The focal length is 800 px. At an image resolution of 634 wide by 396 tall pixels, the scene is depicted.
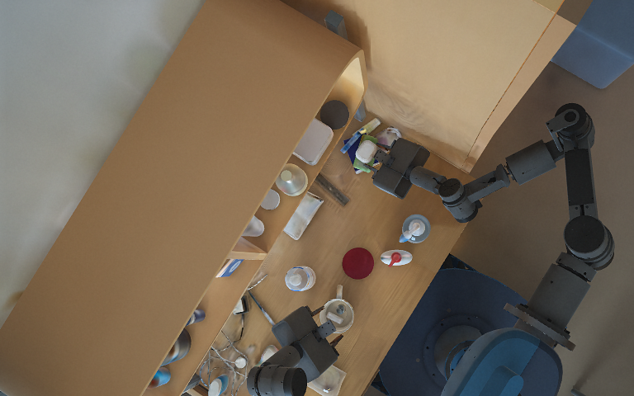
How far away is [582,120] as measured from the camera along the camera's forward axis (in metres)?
1.663

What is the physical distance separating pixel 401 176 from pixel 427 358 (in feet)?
2.724

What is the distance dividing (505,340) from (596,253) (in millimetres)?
261

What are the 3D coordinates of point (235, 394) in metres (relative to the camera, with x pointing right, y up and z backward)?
(-0.215, -0.521, -2.111)

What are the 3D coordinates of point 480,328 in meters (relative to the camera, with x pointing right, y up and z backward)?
(0.516, -0.414, -2.524)

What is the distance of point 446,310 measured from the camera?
2.548 meters

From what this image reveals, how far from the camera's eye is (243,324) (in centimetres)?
212.0

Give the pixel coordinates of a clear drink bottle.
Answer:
(306, 280)

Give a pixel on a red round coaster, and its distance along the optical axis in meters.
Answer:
(357, 264), 2.108 meters

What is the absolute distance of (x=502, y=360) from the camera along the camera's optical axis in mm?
1620

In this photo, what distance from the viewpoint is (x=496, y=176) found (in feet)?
6.019

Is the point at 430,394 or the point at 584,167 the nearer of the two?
the point at 584,167

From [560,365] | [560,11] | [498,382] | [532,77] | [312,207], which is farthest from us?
[312,207]

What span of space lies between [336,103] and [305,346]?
0.502 metres

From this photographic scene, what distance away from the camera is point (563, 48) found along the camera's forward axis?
2.651 meters

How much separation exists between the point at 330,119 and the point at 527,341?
60.3 cm

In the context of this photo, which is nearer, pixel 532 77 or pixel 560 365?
pixel 532 77

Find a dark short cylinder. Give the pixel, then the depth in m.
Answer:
(338, 110), 1.613 m

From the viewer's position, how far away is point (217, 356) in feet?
6.970

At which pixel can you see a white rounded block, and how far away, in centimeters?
[368,152], 206.6 centimeters

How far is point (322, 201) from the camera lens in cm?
210.5
